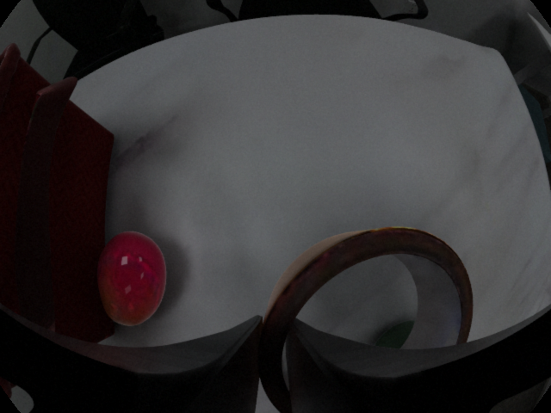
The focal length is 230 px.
### Distance from camera to the surface at (165, 194): does it exceed 90 millimeters? (Y/N)
Y

### How far is the surface at (498, 241) from me, looking through this camera in millimeters? Just the number.
191

### What is the true 3D distance from the tape roll at (427, 255) to the surface at (165, 194) in millimeters? Just the number.
214

### Please tell me the depth of the tape roll at (427, 255) as seen from the camera. Give it in millimeters. Just the number.
68

### So how far away from us is the surface at (443, 61) in this picture in millimeters? Just the number.
217

